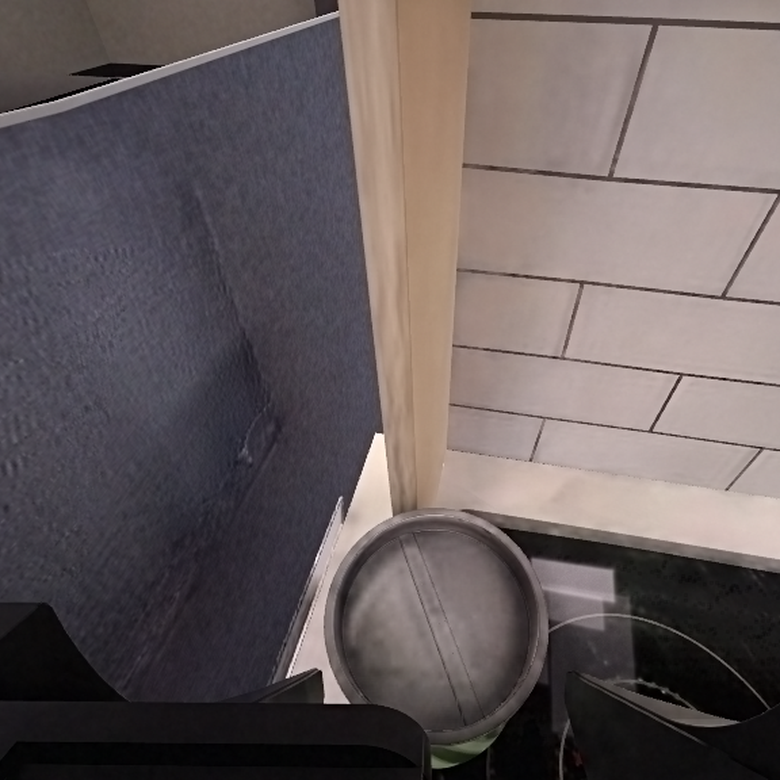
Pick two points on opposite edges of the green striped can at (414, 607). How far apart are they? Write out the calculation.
Actual span ≈ 6.4 cm
Edges: (347, 554), (526, 697)
Apparent span = sqrt((526 - 347)^2 + (697 - 554)^2) = 229 px
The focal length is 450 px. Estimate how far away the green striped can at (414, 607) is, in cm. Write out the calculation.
Depth = focal length * actual span / apparent span = 450 * 6.4 / 229 = 12.6 cm
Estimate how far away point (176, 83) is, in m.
0.289
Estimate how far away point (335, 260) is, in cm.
56.0
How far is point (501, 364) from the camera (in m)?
0.201
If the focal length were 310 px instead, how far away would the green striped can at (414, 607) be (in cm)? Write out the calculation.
Depth = focal length * actual span / apparent span = 310 * 6.4 / 229 = 8.7 cm
